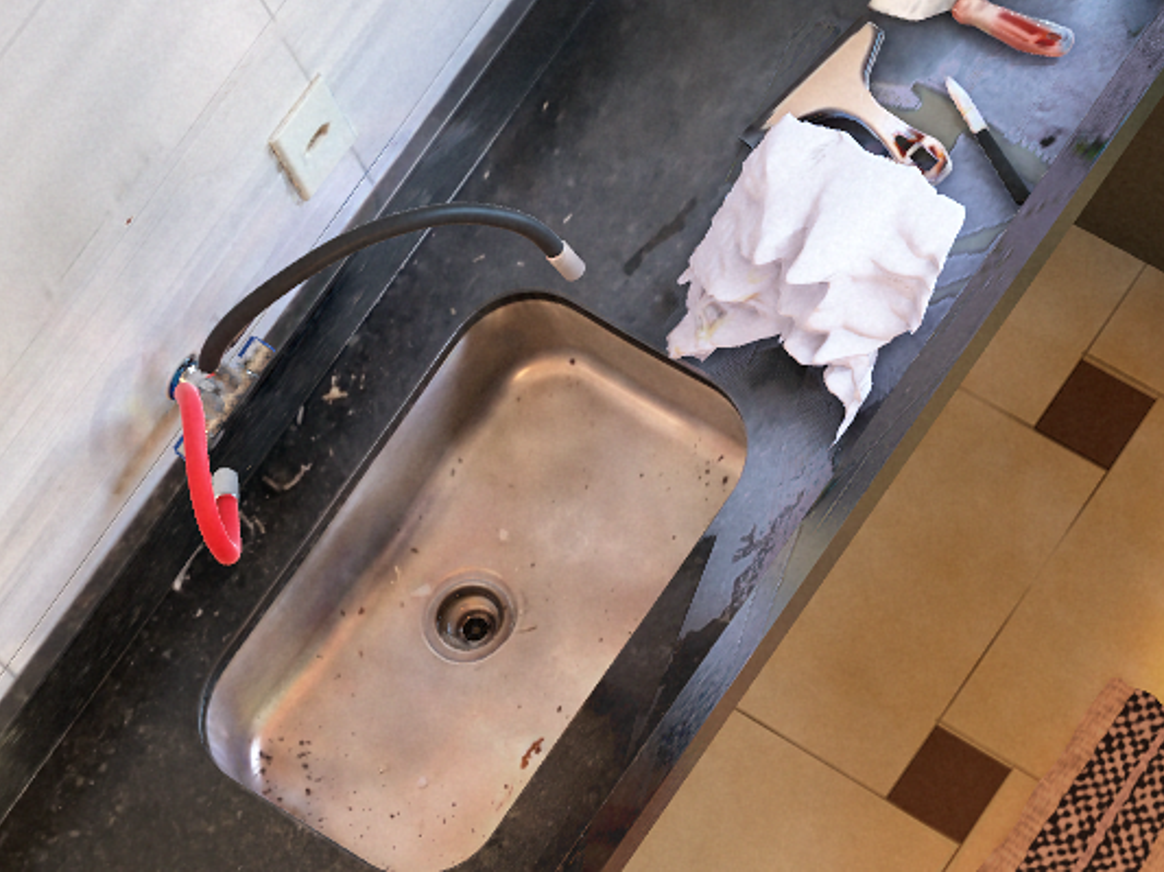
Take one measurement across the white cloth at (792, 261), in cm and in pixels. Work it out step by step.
Real size ≈ 23.5 cm
Edges: (714, 214), (912, 333)
Apparent size = √((912 − 714)² + (333 − 214)²) = 231 px
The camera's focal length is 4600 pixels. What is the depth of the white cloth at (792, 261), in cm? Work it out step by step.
Depth = focal length × real size ÷ apparent size = 4600 × 23.5 ÷ 231 = 468.0 cm
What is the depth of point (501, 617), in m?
4.559
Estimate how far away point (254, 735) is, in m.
4.536
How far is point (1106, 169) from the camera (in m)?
4.416
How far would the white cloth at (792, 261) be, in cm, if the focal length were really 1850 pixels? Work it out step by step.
Depth = focal length × real size ÷ apparent size = 1850 × 23.5 ÷ 231 = 188.2 cm
